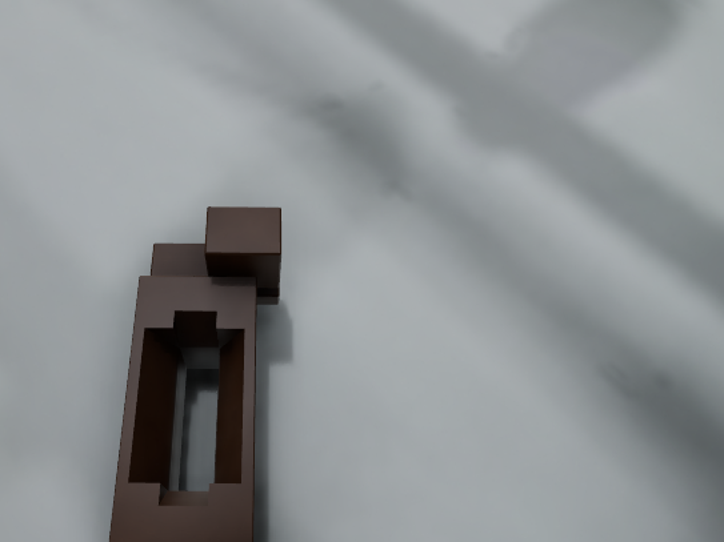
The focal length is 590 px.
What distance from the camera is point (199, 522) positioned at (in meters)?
0.102

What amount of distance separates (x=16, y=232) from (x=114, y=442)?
0.219 feet

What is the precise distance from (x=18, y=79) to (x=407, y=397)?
15.5 centimetres

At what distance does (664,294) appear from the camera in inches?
6.81

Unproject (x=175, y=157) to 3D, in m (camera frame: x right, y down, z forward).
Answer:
(-0.056, -0.034, 0.171)

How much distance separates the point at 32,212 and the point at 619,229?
16.5cm

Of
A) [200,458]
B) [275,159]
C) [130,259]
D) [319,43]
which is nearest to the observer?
[200,458]

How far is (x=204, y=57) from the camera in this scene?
0.628ft

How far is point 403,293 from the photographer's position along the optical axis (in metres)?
0.161

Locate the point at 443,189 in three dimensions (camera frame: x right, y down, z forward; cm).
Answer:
(2.2, -2.3, 17.9)

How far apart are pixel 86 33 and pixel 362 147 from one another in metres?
0.102

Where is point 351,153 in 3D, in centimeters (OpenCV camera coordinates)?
(-0.4, -3.5, 18.1)

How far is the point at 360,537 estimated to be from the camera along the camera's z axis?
130 mm

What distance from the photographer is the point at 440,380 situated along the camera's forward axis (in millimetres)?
151

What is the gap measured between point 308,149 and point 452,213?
0.152ft

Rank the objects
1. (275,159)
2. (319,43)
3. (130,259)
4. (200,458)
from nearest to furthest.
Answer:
(200,458), (130,259), (275,159), (319,43)

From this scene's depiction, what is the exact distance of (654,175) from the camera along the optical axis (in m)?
0.193

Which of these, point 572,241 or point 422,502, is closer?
point 422,502

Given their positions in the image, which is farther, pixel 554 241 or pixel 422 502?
pixel 554 241

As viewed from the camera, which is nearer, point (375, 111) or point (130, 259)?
point (130, 259)

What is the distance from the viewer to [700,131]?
0.670ft

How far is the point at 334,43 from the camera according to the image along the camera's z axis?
0.202 metres
